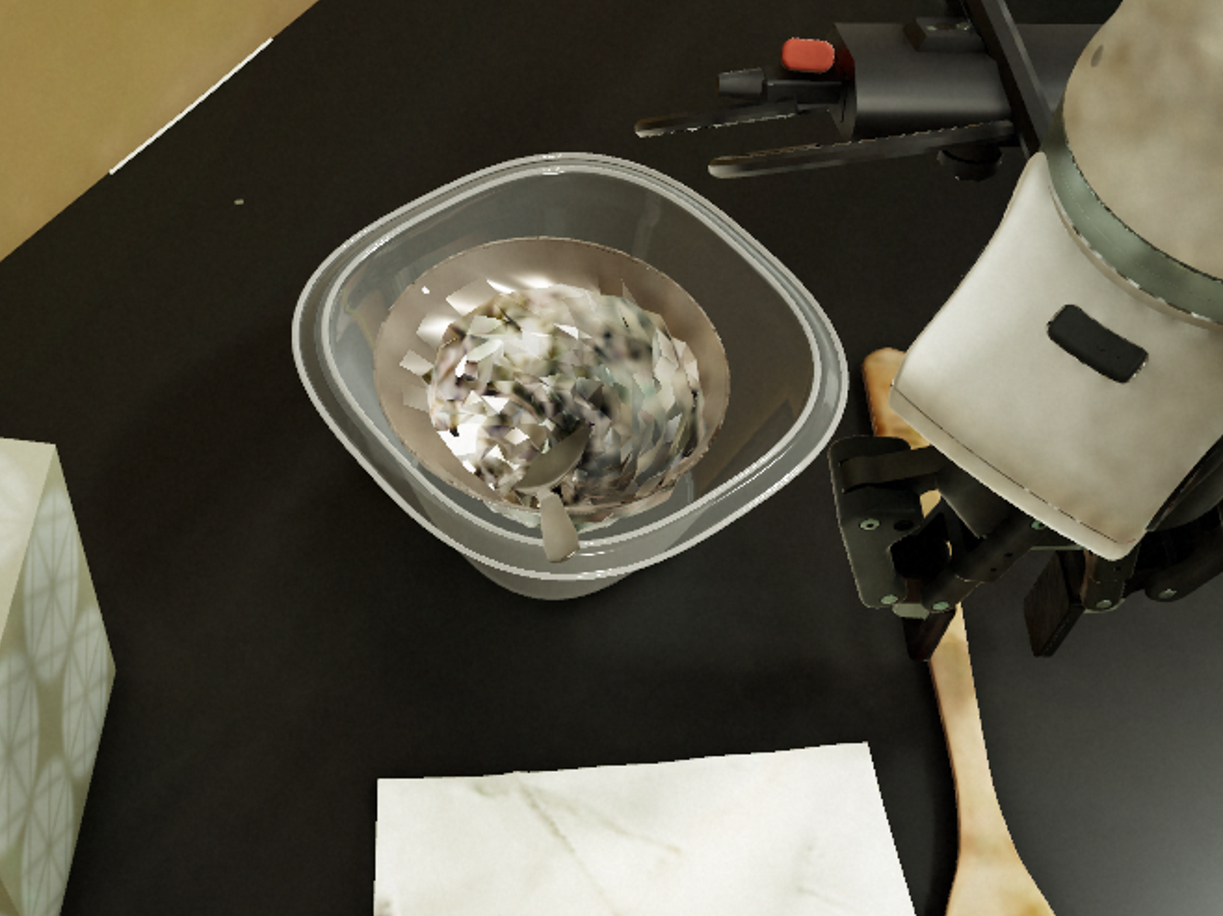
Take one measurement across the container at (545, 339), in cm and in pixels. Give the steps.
Actual size ≈ 11.9 cm
Opposite edges: (405, 288), (696, 463)
Size in the image = √((696 - 405)² + (463 - 288)²) = 340 px
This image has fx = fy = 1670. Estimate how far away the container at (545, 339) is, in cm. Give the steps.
Depth = focal length · actual size / size in the image = 1670 · 11.9 / 340 = 58.5 cm
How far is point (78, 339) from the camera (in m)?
0.64
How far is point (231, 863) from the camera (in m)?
0.53
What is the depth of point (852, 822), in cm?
54.9
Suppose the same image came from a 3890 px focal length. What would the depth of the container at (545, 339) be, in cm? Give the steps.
Depth = focal length · actual size / size in the image = 3890 · 11.9 / 340 = 136.2 cm
